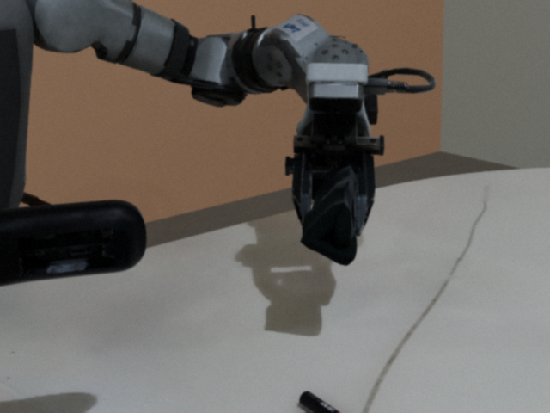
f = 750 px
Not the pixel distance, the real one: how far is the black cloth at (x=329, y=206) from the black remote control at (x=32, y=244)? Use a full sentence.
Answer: The distance from the black cloth at (x=329, y=206) to the black remote control at (x=32, y=244) is 220 millimeters.
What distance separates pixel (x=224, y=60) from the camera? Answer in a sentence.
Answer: The distance from the camera to pixel (x=224, y=60) comes out to 807 millimeters.
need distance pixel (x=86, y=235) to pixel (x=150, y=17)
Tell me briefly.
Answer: The estimated distance from pixel (x=150, y=17) to pixel (x=86, y=235) is 424 millimeters.
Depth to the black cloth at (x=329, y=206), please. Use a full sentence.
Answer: From the viewpoint of this photo, the black cloth at (x=329, y=206) is 537 millimeters away.
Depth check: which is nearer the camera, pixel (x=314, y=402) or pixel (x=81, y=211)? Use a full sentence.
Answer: When pixel (x=314, y=402) and pixel (x=81, y=211) are compared by distance to the camera, the closer is pixel (x=81, y=211).
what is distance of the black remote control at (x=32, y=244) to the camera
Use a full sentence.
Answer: The black remote control at (x=32, y=244) is at a depth of 397 millimeters.
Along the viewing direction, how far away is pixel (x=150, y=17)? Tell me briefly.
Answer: The scene depth at pixel (x=150, y=17) is 772 millimeters.
